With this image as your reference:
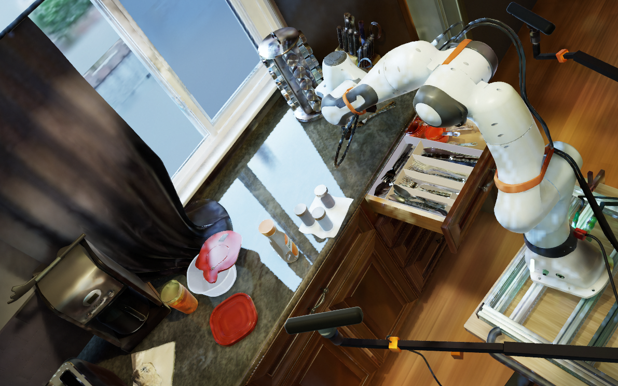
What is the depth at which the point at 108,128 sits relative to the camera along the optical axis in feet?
5.125

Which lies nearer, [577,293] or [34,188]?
[577,293]

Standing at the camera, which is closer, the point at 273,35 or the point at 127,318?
the point at 127,318

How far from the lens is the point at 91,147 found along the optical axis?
1.572 meters

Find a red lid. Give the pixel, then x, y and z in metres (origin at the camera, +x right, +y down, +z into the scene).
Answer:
(238,317), at (-0.218, 0.389, 1.609)

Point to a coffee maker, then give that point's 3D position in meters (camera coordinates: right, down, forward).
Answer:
(89, 274), at (-0.634, 0.235, 1.496)

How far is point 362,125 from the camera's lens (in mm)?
1878

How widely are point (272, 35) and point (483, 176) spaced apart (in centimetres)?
88.6

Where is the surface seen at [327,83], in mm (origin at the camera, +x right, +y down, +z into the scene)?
(54, -321, 1503)

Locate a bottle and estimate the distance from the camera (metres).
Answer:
(277, 244), 1.568 metres

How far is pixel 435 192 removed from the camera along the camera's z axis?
175.2cm

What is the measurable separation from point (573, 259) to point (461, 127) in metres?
0.673

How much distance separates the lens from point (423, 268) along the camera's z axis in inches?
87.58

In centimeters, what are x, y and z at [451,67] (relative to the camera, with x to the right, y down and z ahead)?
(30.3, -26.8, 108.6)

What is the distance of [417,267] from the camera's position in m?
2.193

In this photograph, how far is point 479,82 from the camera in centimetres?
109.1

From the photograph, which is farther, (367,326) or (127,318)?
(367,326)

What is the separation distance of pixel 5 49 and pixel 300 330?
1033 mm

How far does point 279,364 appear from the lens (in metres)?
1.627

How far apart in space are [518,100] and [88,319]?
1.330 metres
